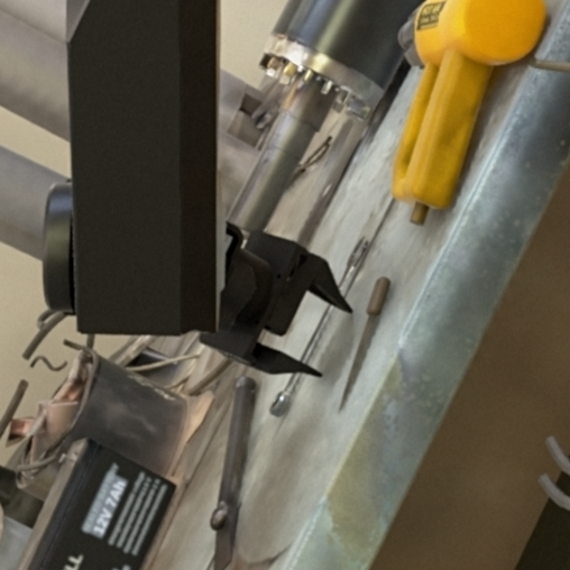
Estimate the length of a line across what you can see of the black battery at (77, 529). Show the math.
Actual size ≈ 10.8 cm
Edge pixels: (40, 513), (144, 559)
Size in the image = √((144 - 40)² + (559 - 513)²) = 114 px
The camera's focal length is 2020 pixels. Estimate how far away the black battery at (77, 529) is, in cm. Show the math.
Distance = focal length × actual size / size in the image = 2020 × 10.8 / 114 = 191.4 cm
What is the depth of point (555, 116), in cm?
156.2
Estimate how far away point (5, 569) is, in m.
1.88
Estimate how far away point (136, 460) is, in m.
1.93
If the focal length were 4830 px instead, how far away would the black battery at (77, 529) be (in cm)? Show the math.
Distance = focal length × actual size / size in the image = 4830 × 10.8 / 114 = 457.6 cm
